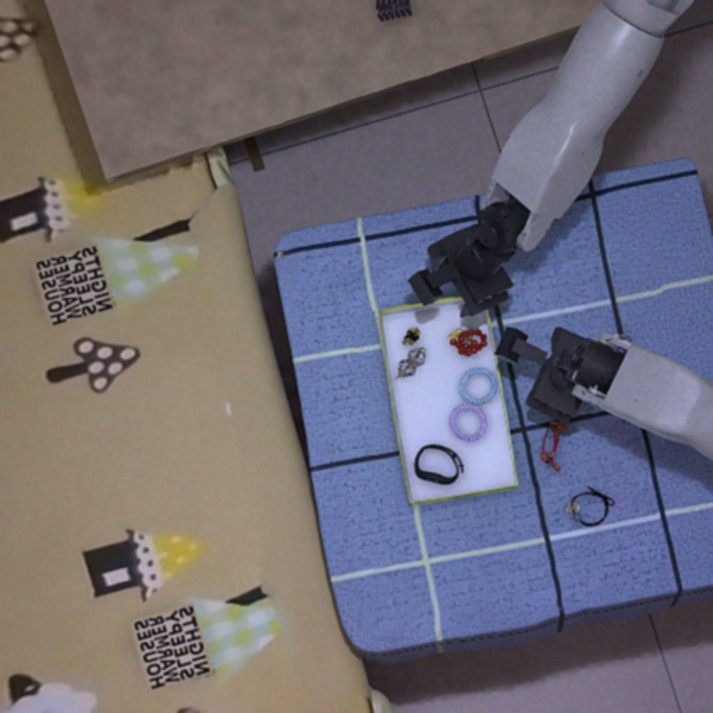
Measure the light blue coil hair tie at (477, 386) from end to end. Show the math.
Physical size ≈ 5.4 cm
Opposite edges: (477, 367), (477, 405)
Apparent size = 405 − 367 = 38 px
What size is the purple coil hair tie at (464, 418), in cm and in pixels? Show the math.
Physical size ≈ 5.6 cm
Opposite edges: (454, 408), (481, 435)
Apparent size = √((481 − 454)² + (435 − 408)²) = 38 px
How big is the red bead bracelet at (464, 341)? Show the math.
Physical size ≈ 4.5 cm
Opposite edges: (456, 348), (480, 330)
Apparent size = √((480 − 456)² + (348 − 330)²) = 30 px
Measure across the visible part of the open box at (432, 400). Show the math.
Physical size ≈ 15.8 cm
Opposite edges: (392, 408), (502, 389)
Apparent size = √((502 − 392)² + (408 − 389)²) = 112 px
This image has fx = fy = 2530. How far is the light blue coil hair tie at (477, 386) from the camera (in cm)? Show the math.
Distance = focal length × physical size / apparent size = 2530 × 5.4 / 38 = 359.5 cm
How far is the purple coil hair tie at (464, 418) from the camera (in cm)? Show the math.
Distance = focal length × physical size / apparent size = 2530 × 5.6 / 38 = 372.8 cm
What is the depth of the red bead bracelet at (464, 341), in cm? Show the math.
Distance = focal length × physical size / apparent size = 2530 × 4.5 / 30 = 379.5 cm
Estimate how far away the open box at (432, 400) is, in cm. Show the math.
Distance = focal length × physical size / apparent size = 2530 × 15.8 / 112 = 356.9 cm
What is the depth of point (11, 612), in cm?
364.3
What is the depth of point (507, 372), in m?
3.618
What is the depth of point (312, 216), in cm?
418.0
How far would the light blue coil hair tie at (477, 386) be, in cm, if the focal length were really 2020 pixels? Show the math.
Distance = focal length × physical size / apparent size = 2020 × 5.4 / 38 = 287.1 cm
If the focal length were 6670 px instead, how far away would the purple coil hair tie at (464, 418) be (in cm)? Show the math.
Distance = focal length × physical size / apparent size = 6670 × 5.6 / 38 = 982.9 cm
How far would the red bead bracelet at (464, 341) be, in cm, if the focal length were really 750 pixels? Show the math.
Distance = focal length × physical size / apparent size = 750 × 4.5 / 30 = 112.5 cm
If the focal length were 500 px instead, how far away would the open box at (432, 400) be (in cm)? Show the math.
Distance = focal length × physical size / apparent size = 500 × 15.8 / 112 = 70.5 cm
